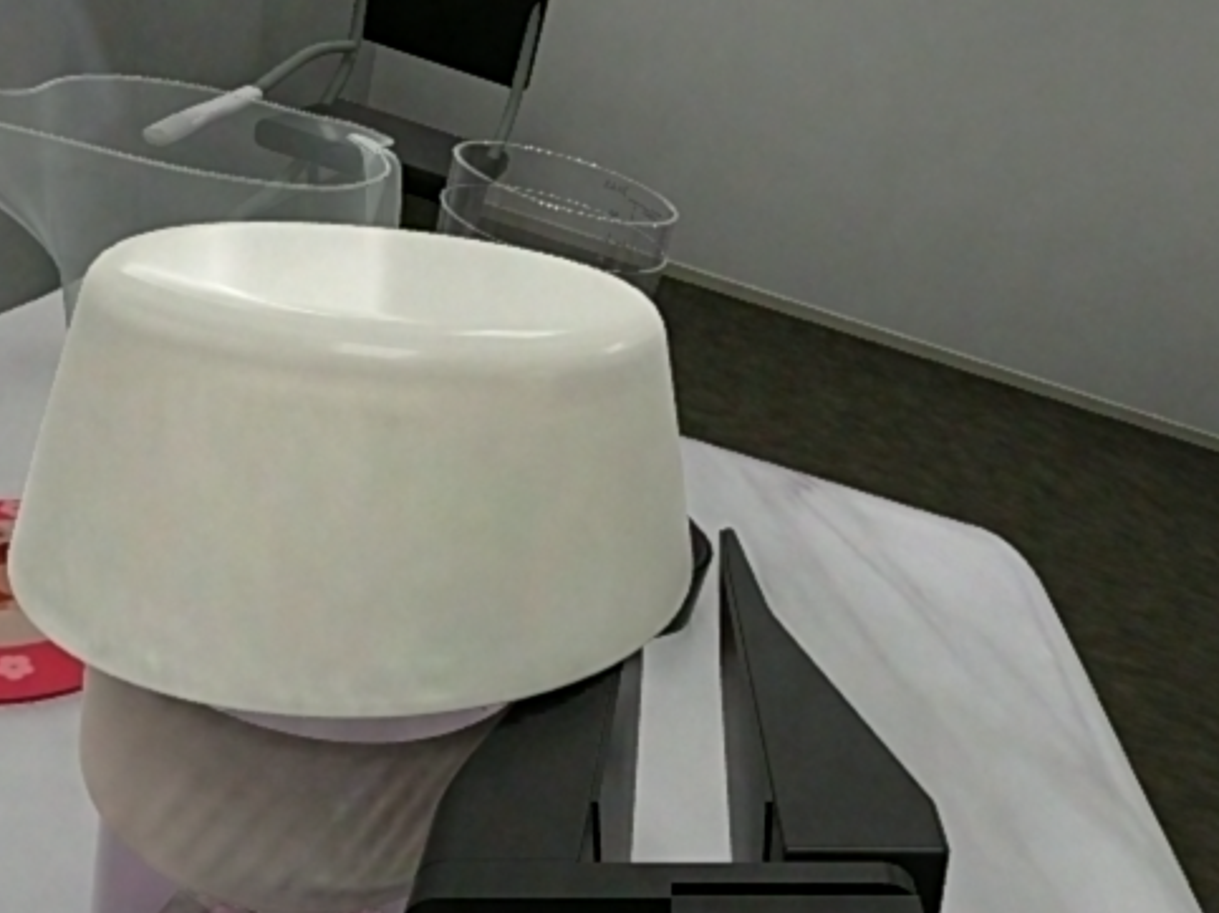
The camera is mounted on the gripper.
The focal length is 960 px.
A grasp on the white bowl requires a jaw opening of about 9.5 centimeters.
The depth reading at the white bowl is 12.3 centimeters.
